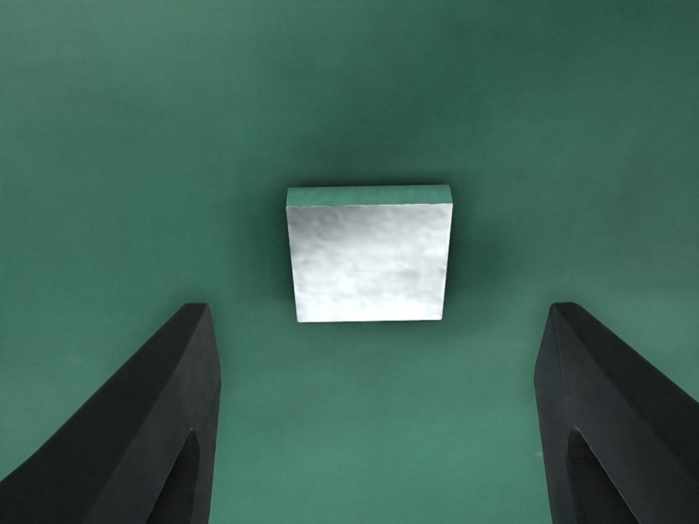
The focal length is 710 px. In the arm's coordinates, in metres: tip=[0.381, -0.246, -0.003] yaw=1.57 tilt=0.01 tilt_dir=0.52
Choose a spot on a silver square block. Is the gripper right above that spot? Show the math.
Silver square block: pixel (333, 266)
Where the gripper would land: (377, 304)
Gap right in the image ≈ -0.005 m
Gap up in the image ≈ 0.007 m
Image right, in the arm's axes = (cos(yaw), sin(yaw)) = (cos(1.57), sin(1.57)) = (0.001, 1.000)
Image up, in the arm's axes = (-sin(yaw), cos(yaw)) = (-1.000, 0.001)
Move = gap right * image right + gap up * image up = -0.005 * (0.001, 1.000) + 0.007 * (-1.000, 0.001) = (-0.007, -0.005) m
Target = tip + move = (0.381, -0.246) + (-0.007, -0.005) = (0.374, -0.251) m
Length of the move = sqrt((-0.007)^2 + (-0.005)^2) = 0.009 m
Lined up (within 0.02 m)? 0.009 < 0.02, so yes
